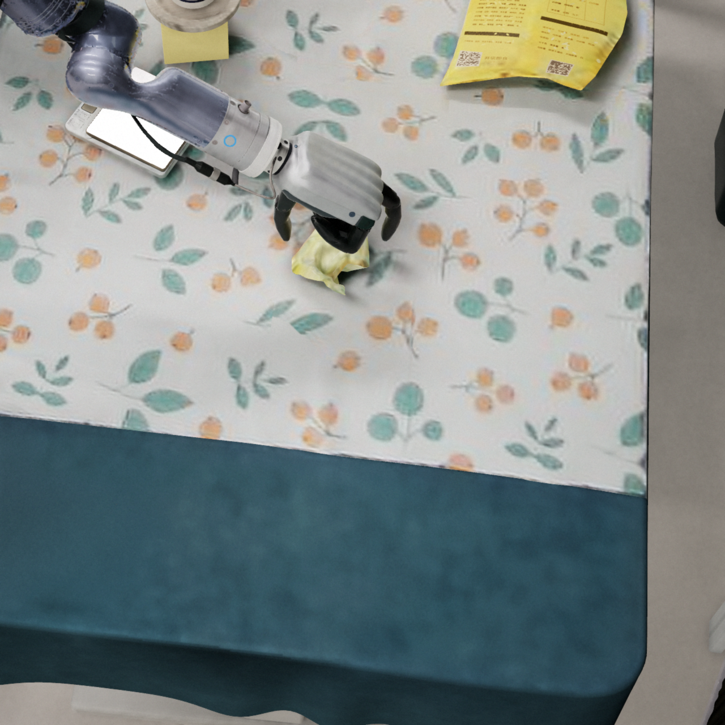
Estimate depth: the spot at pixel column 504, row 293. I need it in metres. Digits only.
1.66
Report the depth value at the spot at pixel column 250, row 315. I need it in metres. Digits only.
1.63
What's the depth of the spot at pixel column 273, row 251 in this frame? I need it in metres. Digits only.
1.66
How far away does the spot at pixel column 554, row 368 sit from the point where this was shot? I need it in metres. Digits only.
1.62
